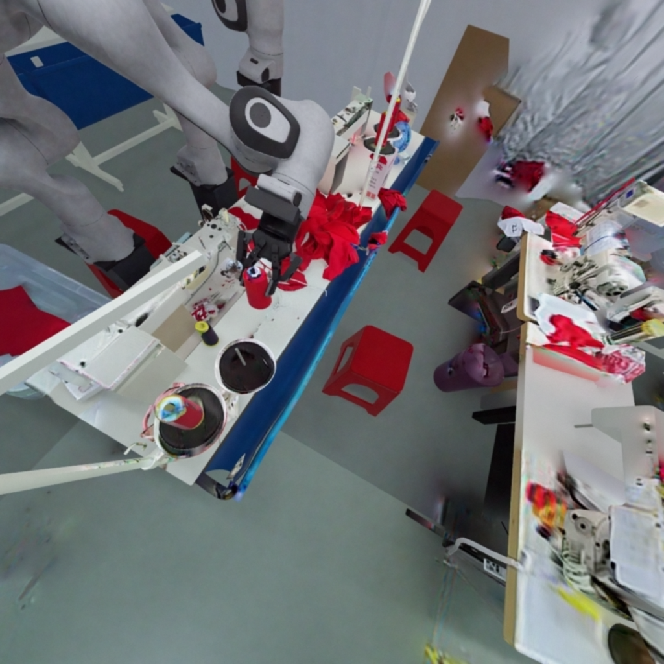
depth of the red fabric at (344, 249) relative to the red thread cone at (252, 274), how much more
I'd say 52.0 centimetres.
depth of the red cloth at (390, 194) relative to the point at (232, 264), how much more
I'd say 29.9 centimetres.
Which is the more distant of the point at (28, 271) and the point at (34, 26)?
I think the point at (28, 271).
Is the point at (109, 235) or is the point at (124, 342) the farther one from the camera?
It's the point at (109, 235).
